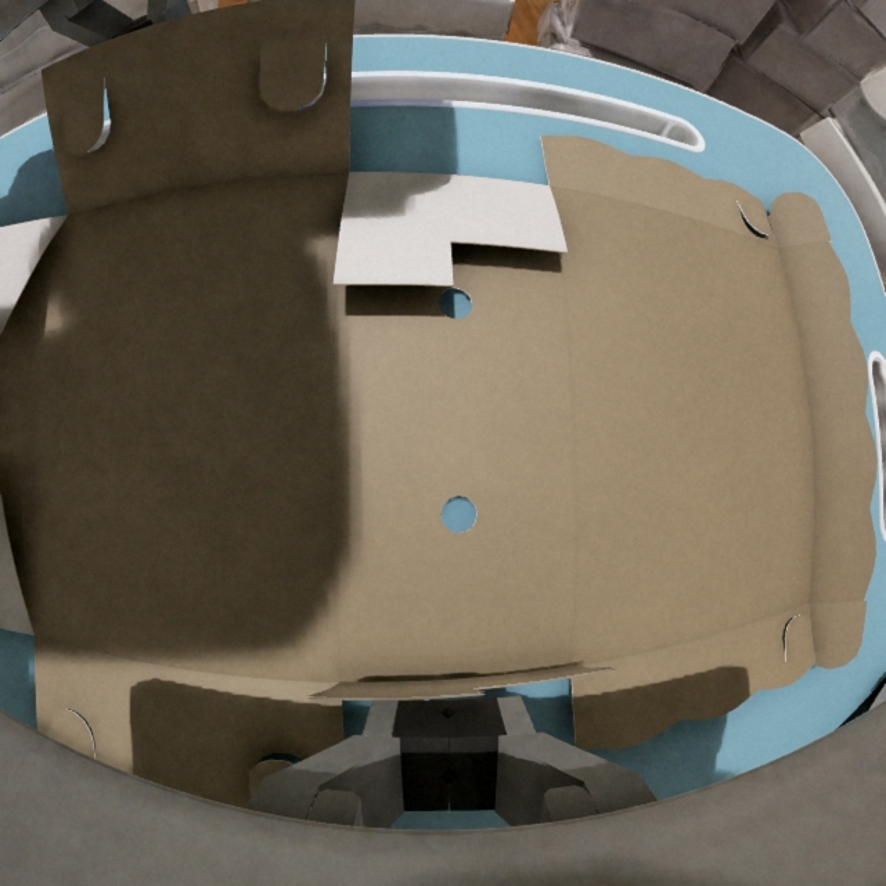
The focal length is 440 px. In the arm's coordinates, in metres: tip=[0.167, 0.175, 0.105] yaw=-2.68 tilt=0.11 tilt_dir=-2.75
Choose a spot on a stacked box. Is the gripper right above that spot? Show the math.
Stacked box: pixel (654, 33)
Where the gripper would land: (437, 685)
Offset right in the picture ≈ 0.183 m
Offset up in the picture ≈ 0.401 m
Picture right, in the arm's axes = (cos(yaw), sin(yaw)) = (cos(-2.68), sin(-2.68)) = (-0.895, -0.445)
Picture up, in the arm's axes = (-sin(yaw), cos(yaw)) = (0.445, -0.895)
Move = offset right · picture right + offset up · picture up = 0.183 · (-0.895, -0.445) + 0.401 · (0.445, -0.895) = (0.015, -0.440) m
New position = tip + move = (0.167, 0.175) + (0.015, -0.440) = (0.182, -0.265) m
Length of the move = √(0.015² + (-0.440)²) = 0.440 m
Lined up (within 0.02 m)? 0.440 ≥ 0.02, so no
